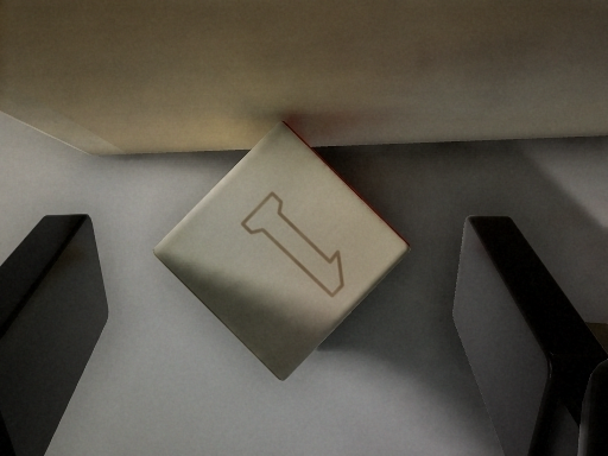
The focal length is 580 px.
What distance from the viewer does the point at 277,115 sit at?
0.094 meters

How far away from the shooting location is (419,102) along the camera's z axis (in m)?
0.089

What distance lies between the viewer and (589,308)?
12.2 cm

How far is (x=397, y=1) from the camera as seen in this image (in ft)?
0.174

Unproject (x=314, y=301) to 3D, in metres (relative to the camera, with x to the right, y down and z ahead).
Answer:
(0.002, 0.012, 0.091)

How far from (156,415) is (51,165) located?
57 millimetres

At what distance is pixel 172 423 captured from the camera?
0.121m

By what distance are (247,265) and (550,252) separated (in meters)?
0.069

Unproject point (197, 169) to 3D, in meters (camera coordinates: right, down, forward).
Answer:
(-0.023, -0.013, 0.123)

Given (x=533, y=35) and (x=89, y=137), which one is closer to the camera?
(x=533, y=35)

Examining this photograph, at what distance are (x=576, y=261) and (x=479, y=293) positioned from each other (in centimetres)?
4.6

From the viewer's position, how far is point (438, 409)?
0.121m

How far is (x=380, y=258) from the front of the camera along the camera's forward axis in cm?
9.2

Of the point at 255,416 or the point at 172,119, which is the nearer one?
the point at 172,119

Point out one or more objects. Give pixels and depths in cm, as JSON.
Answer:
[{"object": "wooden block", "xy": [278, 299], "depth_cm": 9.1}]

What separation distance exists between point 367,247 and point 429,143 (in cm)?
4.2

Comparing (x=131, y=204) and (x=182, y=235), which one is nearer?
(x=182, y=235)

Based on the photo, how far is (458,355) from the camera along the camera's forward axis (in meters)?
0.122
